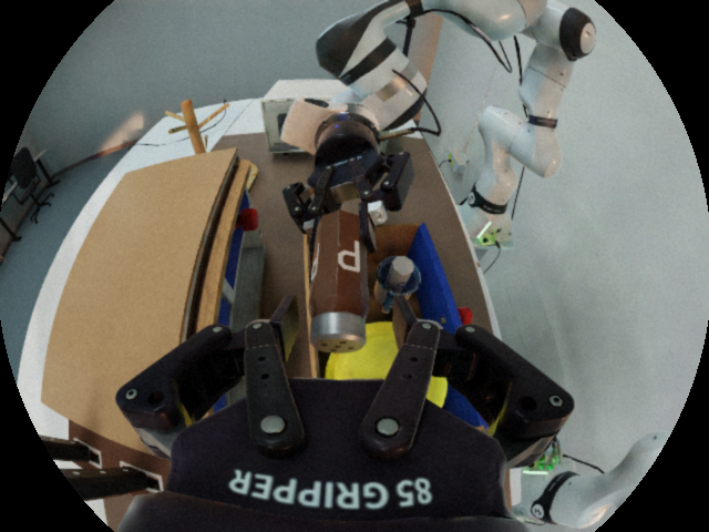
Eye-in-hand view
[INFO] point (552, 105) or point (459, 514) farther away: Point (552, 105).
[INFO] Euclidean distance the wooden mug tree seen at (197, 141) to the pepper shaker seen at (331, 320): 50.3 cm.
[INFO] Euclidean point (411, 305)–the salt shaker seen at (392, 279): 8.9 cm.
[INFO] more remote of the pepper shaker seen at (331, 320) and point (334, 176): Point (334, 176).
